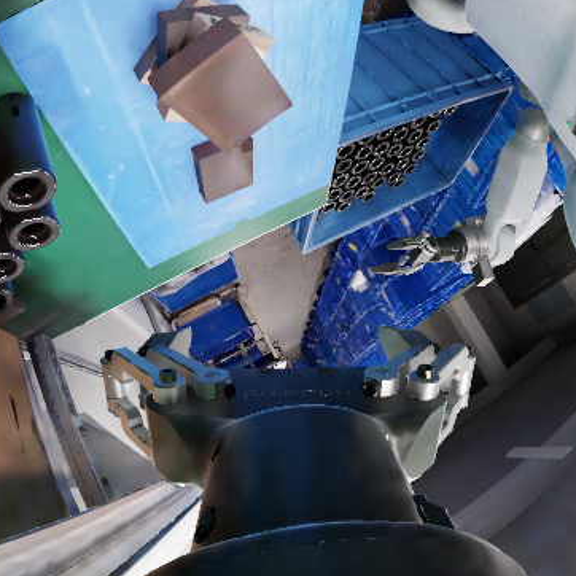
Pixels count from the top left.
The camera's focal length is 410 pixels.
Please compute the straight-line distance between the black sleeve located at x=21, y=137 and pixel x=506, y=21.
455mm
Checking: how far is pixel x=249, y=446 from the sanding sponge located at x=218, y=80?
273mm
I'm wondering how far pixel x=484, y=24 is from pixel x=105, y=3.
379mm
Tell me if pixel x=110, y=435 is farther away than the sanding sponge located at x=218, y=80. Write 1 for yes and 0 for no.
1
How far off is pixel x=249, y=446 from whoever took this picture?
80mm
